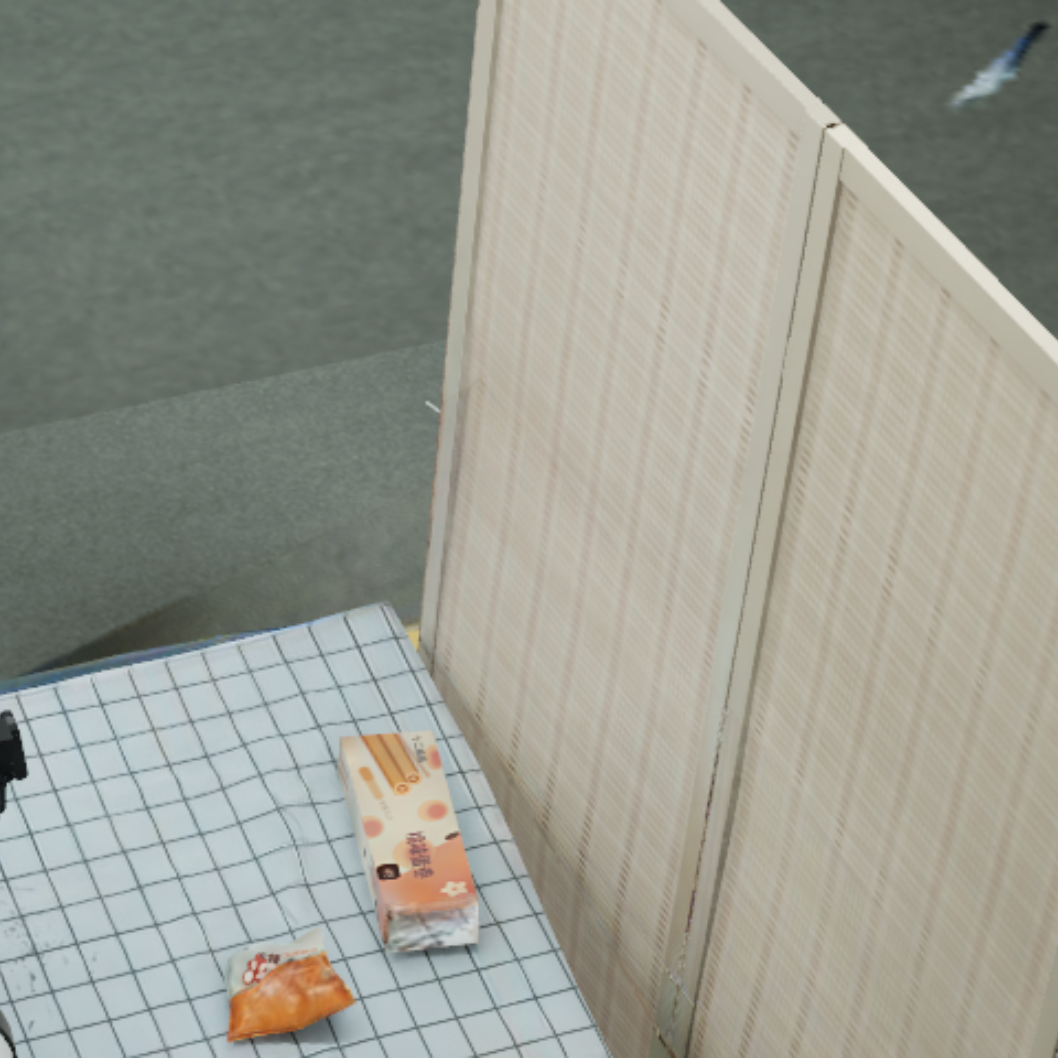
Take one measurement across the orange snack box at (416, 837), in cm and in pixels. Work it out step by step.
True size ≈ 9.4 cm
Endpoints: (359, 852), (458, 826)
Apparent size = √((458 − 359)² + (852 − 826)²) = 102 px
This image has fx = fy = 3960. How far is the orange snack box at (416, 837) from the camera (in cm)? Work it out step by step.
Depth = focal length × true size / apparent size = 3960 × 9.4 / 102 = 364.9 cm
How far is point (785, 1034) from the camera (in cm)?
349.8
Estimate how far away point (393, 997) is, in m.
3.56
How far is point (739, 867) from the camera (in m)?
3.49
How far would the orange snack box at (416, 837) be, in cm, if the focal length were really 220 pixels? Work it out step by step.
Depth = focal length × true size / apparent size = 220 × 9.4 / 102 = 20.3 cm
